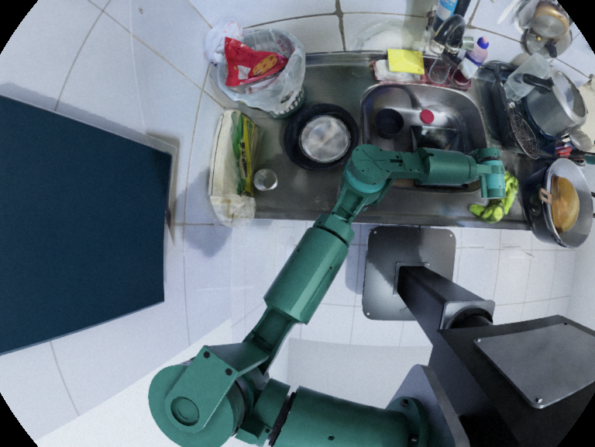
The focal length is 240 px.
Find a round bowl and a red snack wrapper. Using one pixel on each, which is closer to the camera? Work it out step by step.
Round bowl: pixel (321, 129), depth ≈ 63.1 cm
Red snack wrapper: pixel (259, 61), depth ≈ 55.6 cm
Compare the depths: 55.6 < 63.1
Closer to the camera: red snack wrapper
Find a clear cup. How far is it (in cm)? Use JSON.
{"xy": [267, 176], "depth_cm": 66.7}
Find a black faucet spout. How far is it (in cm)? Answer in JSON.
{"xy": [455, 21], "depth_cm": 21.0}
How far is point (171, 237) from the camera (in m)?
0.459
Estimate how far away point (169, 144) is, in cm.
42.9
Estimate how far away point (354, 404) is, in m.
0.173
